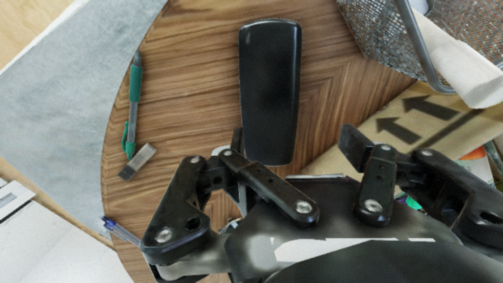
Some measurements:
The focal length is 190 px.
the spot at pixel 129,104 approach depth from fingertips: 0.074 m.
forward gripper travel left to the mesh container at 357,11: 0.031 m.
lateral gap from the jaws to the green pen at 132,96: Left 0.168 m.
hand-frame displacement to the pen at 118,229: Left 0.253 m, then down 0.206 m, then forward 0.061 m.
the black glasses case at 262,60 offset from fingertips: Left 0.023 m, then up 0.053 m, then forward 0.048 m.
